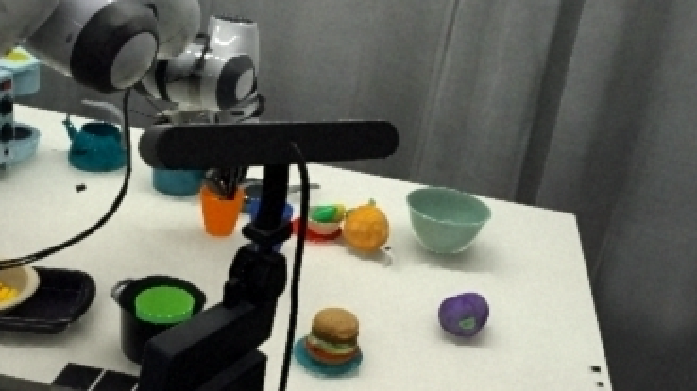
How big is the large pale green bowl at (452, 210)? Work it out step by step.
Physical size ~ 15.9 cm
Opposite edges: (410, 221), (489, 221)
Size in pixels = 489 - 410 = 79 px
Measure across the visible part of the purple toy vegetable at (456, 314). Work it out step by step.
Physical size ~ 8.3 cm
Opposite edges: (438, 314), (489, 314)
Size in pixels = 489 - 438 = 51 px
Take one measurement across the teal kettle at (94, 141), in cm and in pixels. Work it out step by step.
Physical size ~ 14.1 cm
Opposite edges: (94, 102), (94, 171)
Size in pixels = 171 - 102 = 69 px
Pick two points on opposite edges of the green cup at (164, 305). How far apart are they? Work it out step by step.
Physical size ~ 7.6 cm
Opposite edges: (136, 305), (192, 305)
Size in pixels = 192 - 136 = 56 px
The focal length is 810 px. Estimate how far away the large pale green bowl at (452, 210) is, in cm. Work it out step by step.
Depth = focal length * physical size / size in pixels = 810 * 15.9 / 79 = 163.0 cm
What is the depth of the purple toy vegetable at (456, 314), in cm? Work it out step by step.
Depth = focal length * physical size / size in pixels = 810 * 8.3 / 51 = 131.8 cm
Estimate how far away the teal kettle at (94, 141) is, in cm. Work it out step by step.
Depth = focal length * physical size / size in pixels = 810 * 14.1 / 69 = 165.5 cm
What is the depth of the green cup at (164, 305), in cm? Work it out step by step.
Depth = focal length * physical size / size in pixels = 810 * 7.6 / 56 = 109.9 cm
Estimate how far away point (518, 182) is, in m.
2.13
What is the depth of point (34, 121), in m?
1.84
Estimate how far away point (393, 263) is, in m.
1.51
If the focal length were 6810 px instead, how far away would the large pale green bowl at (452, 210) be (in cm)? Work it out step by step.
Depth = focal length * physical size / size in pixels = 6810 * 15.9 / 79 = 1370.6 cm
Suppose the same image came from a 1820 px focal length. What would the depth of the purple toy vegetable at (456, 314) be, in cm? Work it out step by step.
Depth = focal length * physical size / size in pixels = 1820 * 8.3 / 51 = 296.2 cm
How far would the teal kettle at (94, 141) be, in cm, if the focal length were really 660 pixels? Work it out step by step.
Depth = focal length * physical size / size in pixels = 660 * 14.1 / 69 = 134.9 cm
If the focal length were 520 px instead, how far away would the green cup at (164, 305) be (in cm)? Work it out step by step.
Depth = focal length * physical size / size in pixels = 520 * 7.6 / 56 = 70.6 cm
